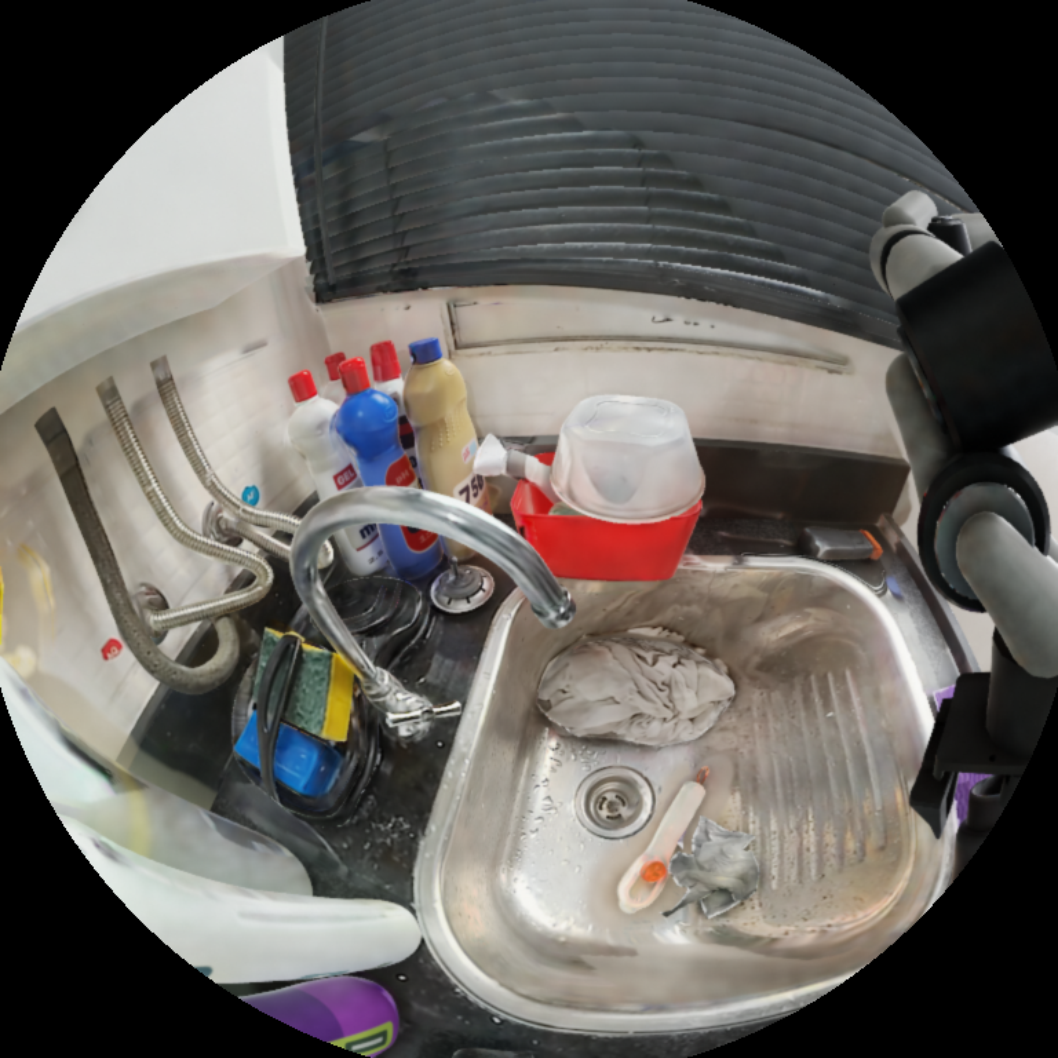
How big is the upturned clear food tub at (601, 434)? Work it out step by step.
Physical size ~ 13.4 cm
Edge pixels: (553, 459), (698, 459)
Size in pixels = 698 - 553 = 145 px
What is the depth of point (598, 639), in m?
0.49
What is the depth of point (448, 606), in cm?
37.4
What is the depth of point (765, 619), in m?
0.41
